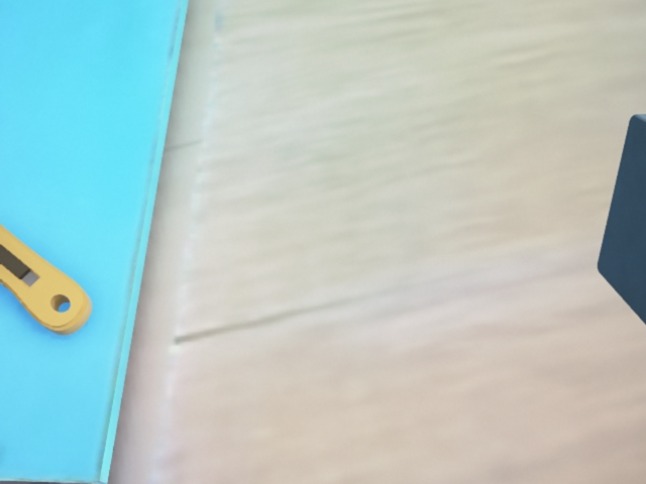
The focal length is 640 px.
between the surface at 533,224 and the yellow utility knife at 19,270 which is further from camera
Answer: Looks like the surface at 533,224.
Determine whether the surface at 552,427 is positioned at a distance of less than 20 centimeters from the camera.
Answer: no
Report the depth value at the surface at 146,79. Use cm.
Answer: About 33.2 centimeters.
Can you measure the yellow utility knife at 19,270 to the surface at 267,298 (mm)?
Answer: Approximately 108 millimeters.
